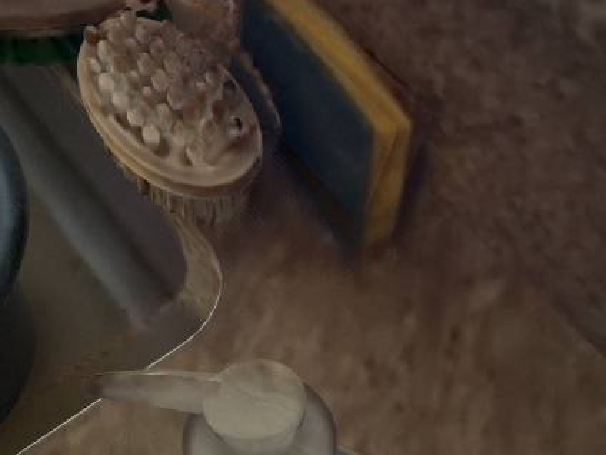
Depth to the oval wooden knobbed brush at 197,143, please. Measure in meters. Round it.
about 0.30 m
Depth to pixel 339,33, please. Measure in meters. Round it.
about 0.33 m
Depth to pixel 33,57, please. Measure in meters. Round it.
about 0.39 m
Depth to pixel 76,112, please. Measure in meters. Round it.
about 0.43 m
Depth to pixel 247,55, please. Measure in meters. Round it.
about 0.36 m
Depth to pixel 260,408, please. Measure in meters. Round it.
about 0.14 m
